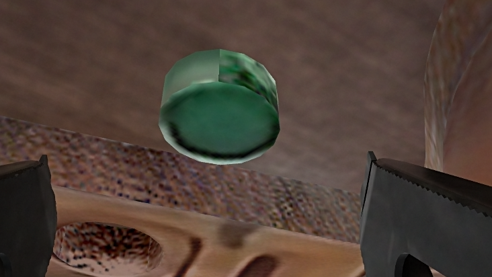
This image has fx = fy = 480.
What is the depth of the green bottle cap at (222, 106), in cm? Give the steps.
Real span ~ 2.7 cm
Endpoints: (162, 98), (278, 115)
Span in the image = sqrt((278 - 162)**2 + (115 - 98)**2) = 117 px
Distance from the camera = focal length * real span / span in the image = 480 * 2.7 / 117 = 11.1 cm
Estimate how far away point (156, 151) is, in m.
0.133
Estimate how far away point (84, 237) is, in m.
0.159
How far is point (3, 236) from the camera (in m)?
0.065
